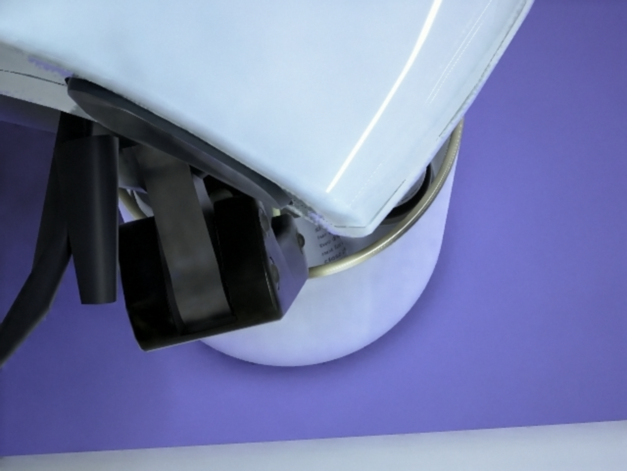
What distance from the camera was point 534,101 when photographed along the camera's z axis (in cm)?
56.7

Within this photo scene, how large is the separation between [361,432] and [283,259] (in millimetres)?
164

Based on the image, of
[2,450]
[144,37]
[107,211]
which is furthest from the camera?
[2,450]

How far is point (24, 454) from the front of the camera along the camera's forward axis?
21.41 inches

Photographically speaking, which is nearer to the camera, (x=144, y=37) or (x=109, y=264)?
(x=144, y=37)

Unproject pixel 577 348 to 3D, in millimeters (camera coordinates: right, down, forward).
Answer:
(70, 30, 549)

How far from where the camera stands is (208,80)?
0.26 meters

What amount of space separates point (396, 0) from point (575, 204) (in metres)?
0.30

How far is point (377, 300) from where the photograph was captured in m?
0.50

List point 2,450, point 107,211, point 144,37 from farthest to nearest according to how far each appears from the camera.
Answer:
point 2,450
point 107,211
point 144,37

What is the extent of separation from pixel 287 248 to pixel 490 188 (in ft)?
0.56

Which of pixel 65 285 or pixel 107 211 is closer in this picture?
pixel 107 211

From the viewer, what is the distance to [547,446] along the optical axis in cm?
54.5

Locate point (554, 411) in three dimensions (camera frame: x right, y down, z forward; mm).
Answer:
(64, 46, 545)

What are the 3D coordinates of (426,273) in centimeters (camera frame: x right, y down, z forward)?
(2.9, 1.0, 53.3)

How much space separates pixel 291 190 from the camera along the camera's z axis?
0.856 feet

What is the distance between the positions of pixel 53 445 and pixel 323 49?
30.3 cm

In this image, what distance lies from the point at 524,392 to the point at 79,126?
26.0 cm

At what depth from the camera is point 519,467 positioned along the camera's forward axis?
544 millimetres

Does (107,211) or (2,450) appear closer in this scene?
(107,211)

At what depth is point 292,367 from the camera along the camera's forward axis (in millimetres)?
549

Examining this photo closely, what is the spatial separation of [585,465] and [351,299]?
0.10m

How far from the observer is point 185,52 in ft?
0.85
